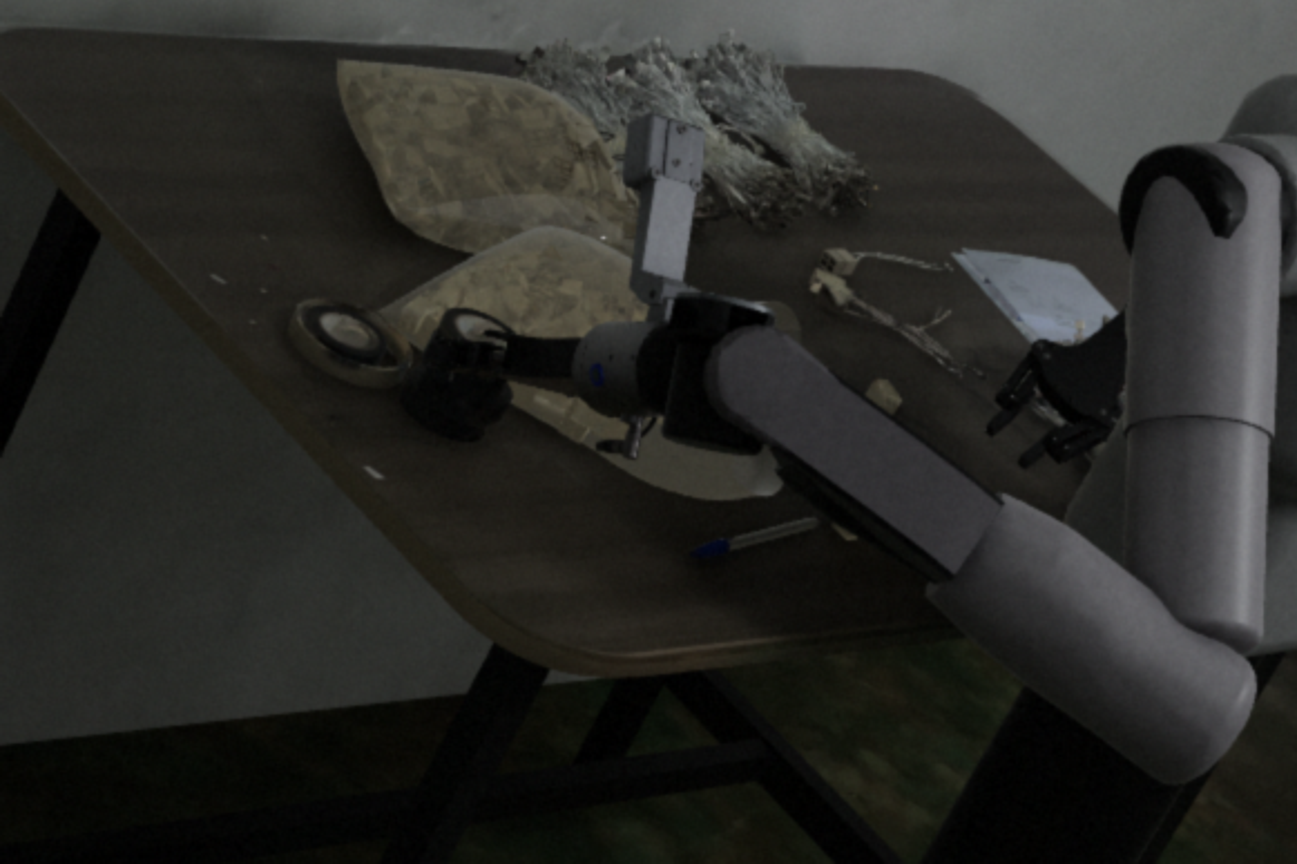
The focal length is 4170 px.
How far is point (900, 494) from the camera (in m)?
2.355
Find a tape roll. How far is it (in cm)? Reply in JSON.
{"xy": [405, 360], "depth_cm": 284.4}
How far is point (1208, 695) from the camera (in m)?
2.399
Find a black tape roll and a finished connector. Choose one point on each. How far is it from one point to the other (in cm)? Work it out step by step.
Black tape roll: at (329, 324), depth ≈ 283.6 cm
Finished connector: at (836, 291), depth ≈ 326.4 cm
Gap across the image ≈ 34.4 cm
Depth gap = 326.4 - 283.6 = 42.8 cm
Total distance = √(gap across the image² + depth gap²) = √(34.4² + 42.8²) = 54.9 cm
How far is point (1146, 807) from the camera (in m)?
2.822
